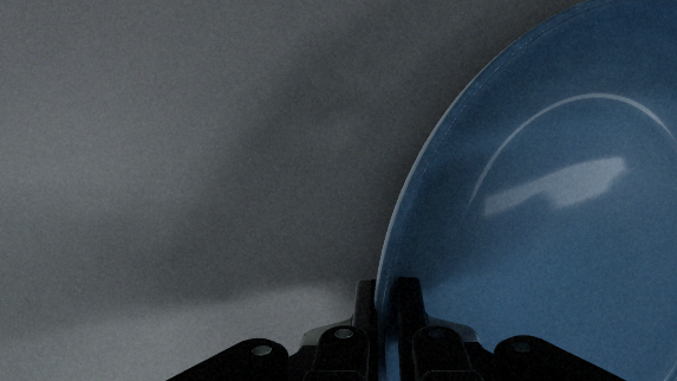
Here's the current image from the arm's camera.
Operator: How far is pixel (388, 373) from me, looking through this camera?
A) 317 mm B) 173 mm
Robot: B)
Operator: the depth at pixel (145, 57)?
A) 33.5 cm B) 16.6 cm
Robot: B)
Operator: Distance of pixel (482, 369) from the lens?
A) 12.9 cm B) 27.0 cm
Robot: A)
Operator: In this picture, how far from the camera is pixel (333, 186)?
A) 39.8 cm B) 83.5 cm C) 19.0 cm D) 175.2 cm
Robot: C)
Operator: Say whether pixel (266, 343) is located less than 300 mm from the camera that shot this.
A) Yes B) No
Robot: A)
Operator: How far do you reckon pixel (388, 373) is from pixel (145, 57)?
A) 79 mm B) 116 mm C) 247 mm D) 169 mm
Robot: B)
